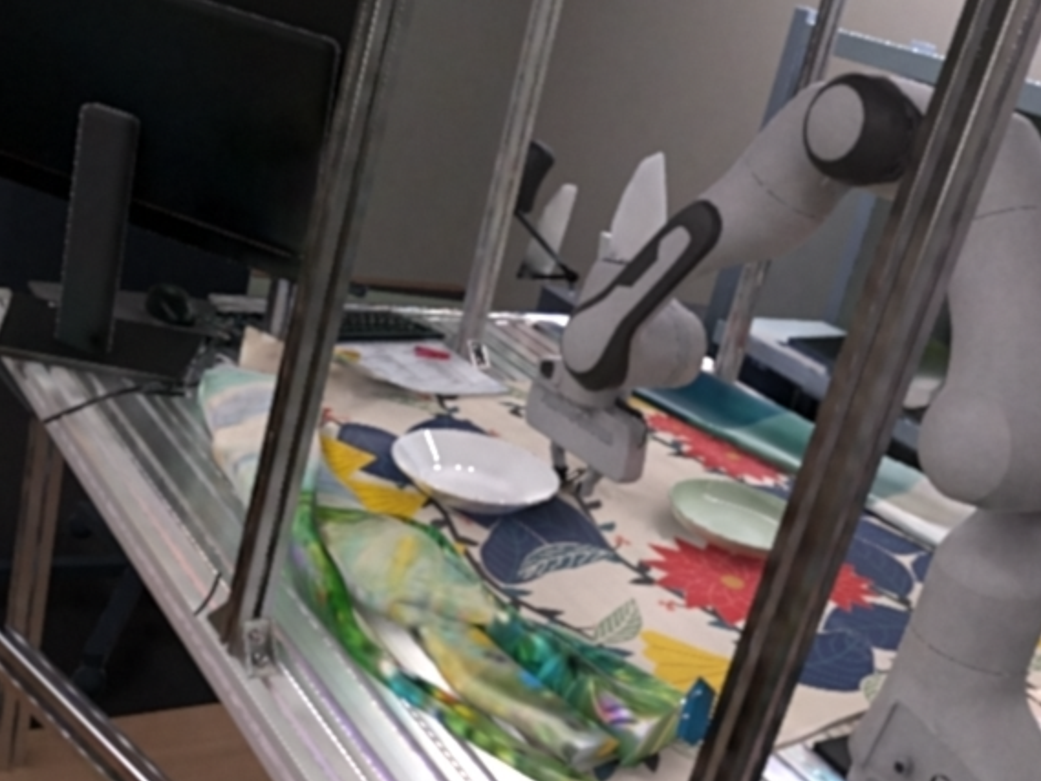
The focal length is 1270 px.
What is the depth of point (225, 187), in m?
1.51
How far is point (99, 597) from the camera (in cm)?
244.8
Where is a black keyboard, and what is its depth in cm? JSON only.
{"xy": [361, 326], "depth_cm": 193.8}
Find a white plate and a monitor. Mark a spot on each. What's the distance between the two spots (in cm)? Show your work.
White plate: at (436, 454), depth: about 156.5 cm
Monitor: at (101, 86), depth: about 153.1 cm
Gap across the image: about 59.7 cm
Depth gap = 156.5 - 153.1 = 3.4 cm
Total distance = sqrt(gap across the image^2 + depth gap^2) = sqrt(59.7^2 + 3.4^2) = 59.8 cm
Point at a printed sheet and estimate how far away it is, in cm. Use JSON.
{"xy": [399, 363], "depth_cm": 188.1}
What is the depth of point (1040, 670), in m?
1.47
